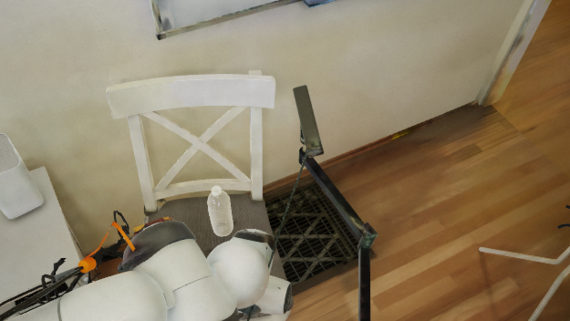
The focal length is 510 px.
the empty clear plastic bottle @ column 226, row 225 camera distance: 147 cm
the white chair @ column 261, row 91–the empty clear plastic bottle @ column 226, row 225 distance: 40 cm
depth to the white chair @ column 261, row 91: 134 cm
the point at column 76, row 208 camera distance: 172 cm
